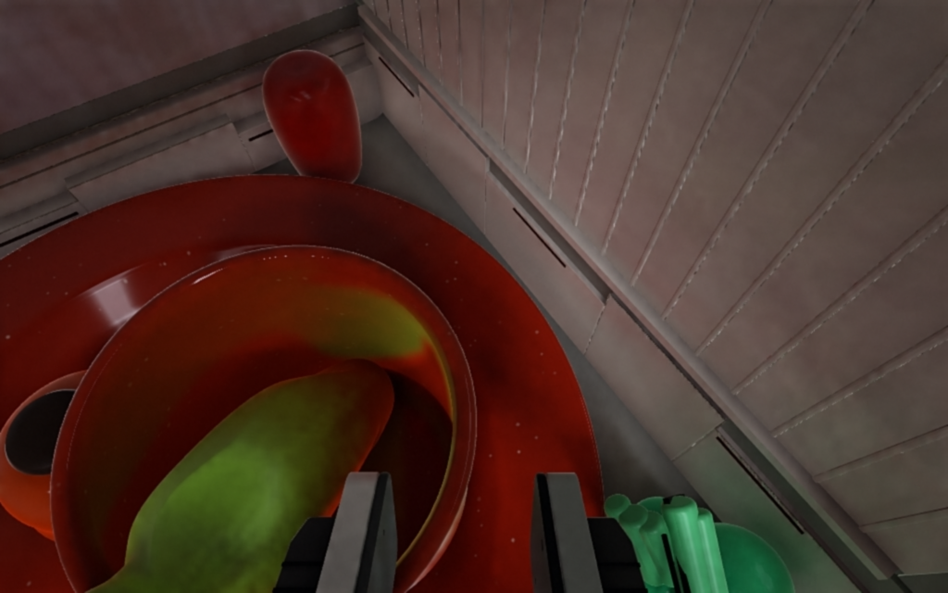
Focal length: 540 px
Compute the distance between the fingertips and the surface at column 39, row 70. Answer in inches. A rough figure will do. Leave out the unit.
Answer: 9
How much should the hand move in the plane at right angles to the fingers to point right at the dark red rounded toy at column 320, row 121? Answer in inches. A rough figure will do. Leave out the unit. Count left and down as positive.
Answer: (2, -1)
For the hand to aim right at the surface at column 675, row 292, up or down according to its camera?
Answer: up
